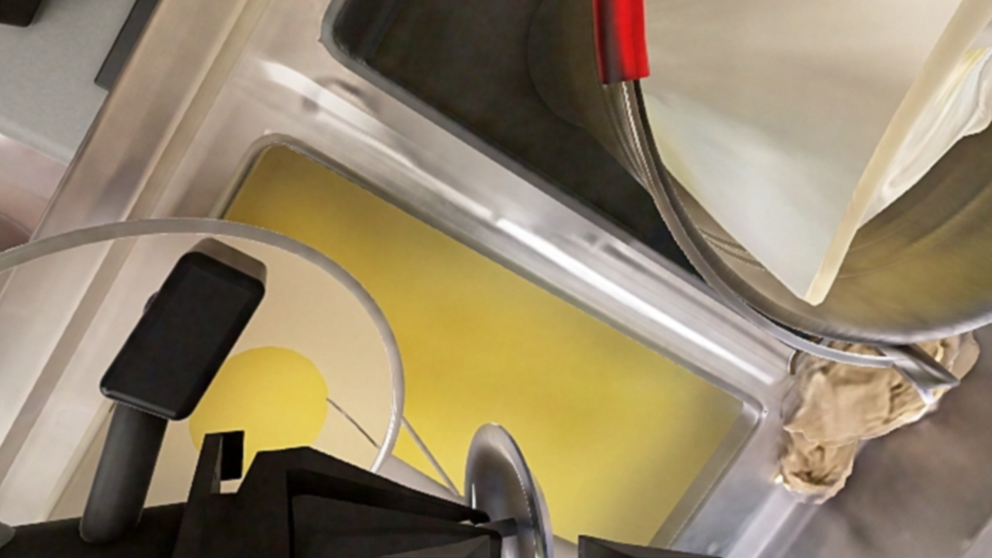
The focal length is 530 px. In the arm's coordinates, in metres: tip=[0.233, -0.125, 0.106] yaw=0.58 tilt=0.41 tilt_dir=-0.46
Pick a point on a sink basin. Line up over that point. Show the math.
Sink basin: at (713, 465)
Spot straight below the gripper: (507, 473)
Error right in the image ≈ 0.202 m
Error up in the image ≈ -0.146 m
Image right, in the arm's axes = (cos(yaw), sin(yaw)) = (cos(0.58), sin(0.58)) = (0.836, 0.548)
Image up, in the arm's axes = (-sin(yaw), cos(yaw)) = (-0.548, 0.836)
Move = error right × image right + error up × image up = 0.202 × (0.836, 0.548) + (-0.146) × (-0.548, 0.836) = (0.249, -0.011) m
New position = tip + move = (0.233, -0.125) + (0.249, -0.011) = (0.482, -0.136) m
Distance to move = √(0.249² + (-0.011)²) = 0.249 m
Lined up before moving (within 0.02 m)? 0.249 ≥ 0.02, so no
